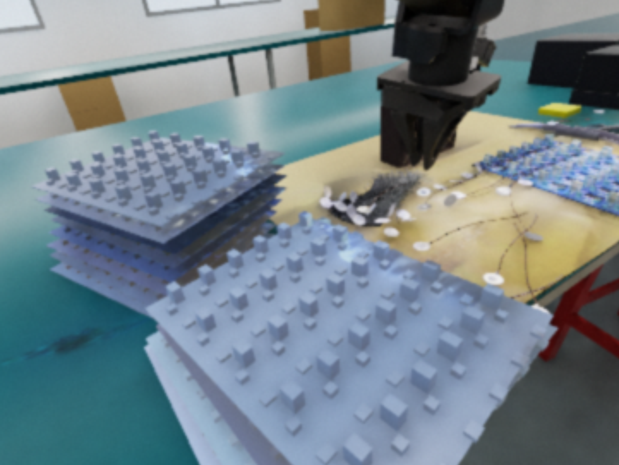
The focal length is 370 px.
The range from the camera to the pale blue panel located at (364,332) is 19 centimeters.
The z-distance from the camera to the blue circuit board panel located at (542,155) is 50 centimeters.
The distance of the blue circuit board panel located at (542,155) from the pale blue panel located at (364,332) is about 43 centimeters.
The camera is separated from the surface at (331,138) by 69 centimeters.
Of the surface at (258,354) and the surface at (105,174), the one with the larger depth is the surface at (105,174).
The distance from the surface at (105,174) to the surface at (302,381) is 29 centimeters.
